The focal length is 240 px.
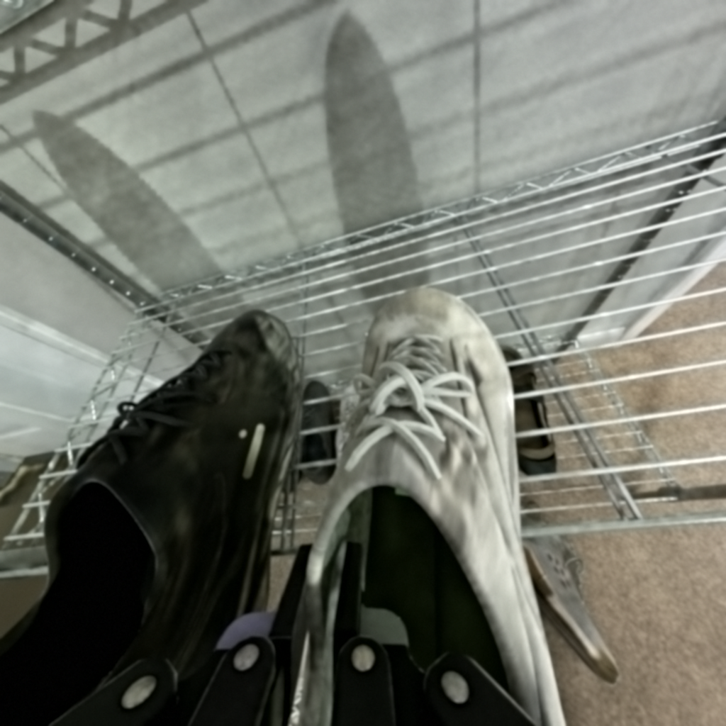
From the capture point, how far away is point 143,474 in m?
0.13

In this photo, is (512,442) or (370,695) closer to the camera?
(370,695)

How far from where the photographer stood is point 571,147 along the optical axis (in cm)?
32.9

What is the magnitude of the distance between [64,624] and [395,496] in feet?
0.65

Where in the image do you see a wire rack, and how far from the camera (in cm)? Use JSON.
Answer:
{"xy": [23, 561], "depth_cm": 25.5}

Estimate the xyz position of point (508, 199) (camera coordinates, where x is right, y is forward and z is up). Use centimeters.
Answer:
(19.5, 32.8, 21.9)

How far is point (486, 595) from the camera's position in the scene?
65mm

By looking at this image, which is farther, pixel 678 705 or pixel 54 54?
pixel 678 705

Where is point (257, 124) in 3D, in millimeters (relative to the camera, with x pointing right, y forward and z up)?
(-122, 283, 276)

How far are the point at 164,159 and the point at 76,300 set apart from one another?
14.10 inches

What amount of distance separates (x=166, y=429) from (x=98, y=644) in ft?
0.43

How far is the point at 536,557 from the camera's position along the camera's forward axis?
0.50 m

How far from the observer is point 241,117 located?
27.7 cm

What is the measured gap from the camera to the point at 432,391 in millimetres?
106

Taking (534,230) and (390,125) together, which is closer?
(390,125)

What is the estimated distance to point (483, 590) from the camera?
0.07m

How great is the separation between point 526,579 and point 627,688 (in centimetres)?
77.3

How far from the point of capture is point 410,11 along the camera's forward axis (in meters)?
0.23
